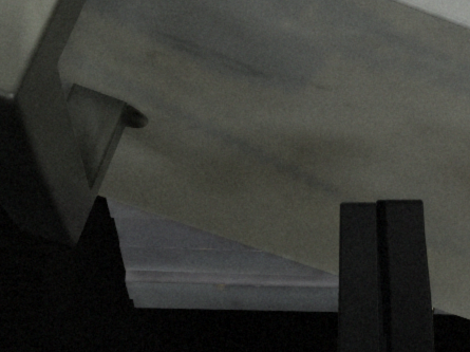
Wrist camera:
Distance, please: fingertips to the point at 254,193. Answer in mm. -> 84 millimetres.
